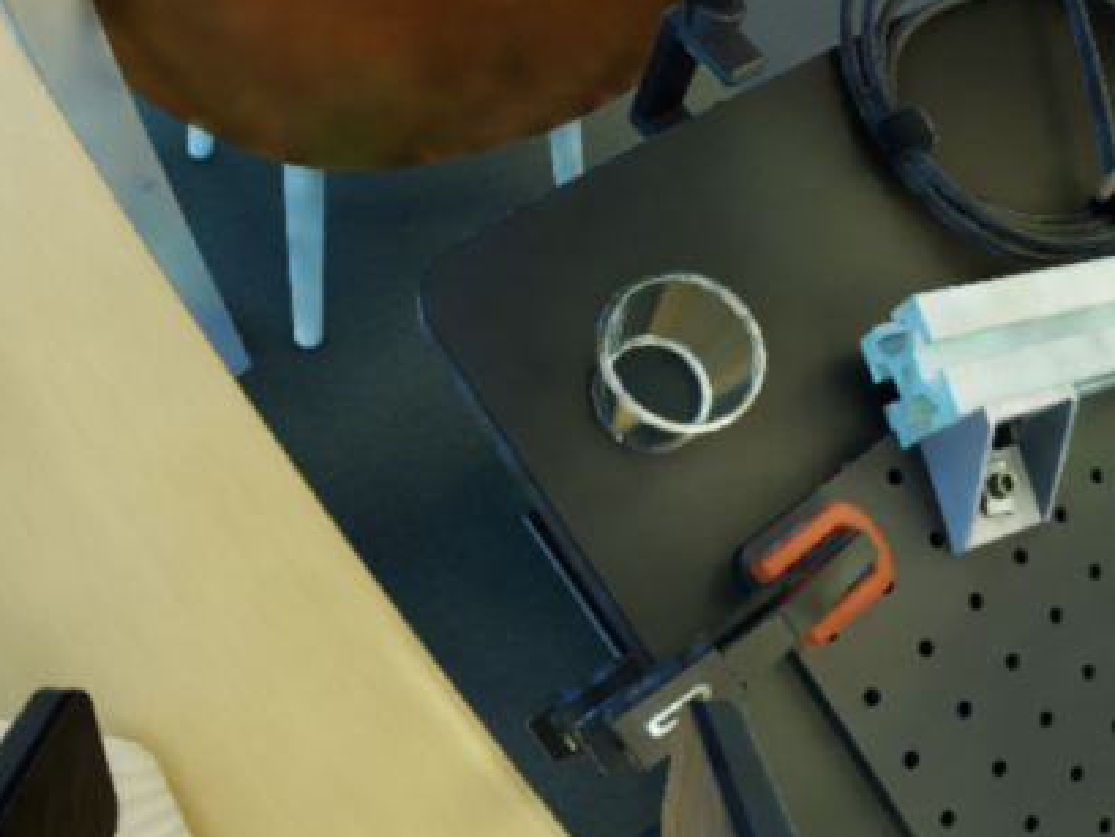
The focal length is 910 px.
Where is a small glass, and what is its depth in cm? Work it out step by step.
Pixel: (691, 361)
Edge pixels: (680, 269), (680, 447)
Apparent size = 447 - 269 = 178 px
Actual size ≈ 5.1 cm
Depth = focal length × actual size / apparent size = 910 × 5.1 / 178 = 26.1 cm
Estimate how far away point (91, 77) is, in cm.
54.1
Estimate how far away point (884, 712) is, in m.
0.25
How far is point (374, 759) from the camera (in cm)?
27.3
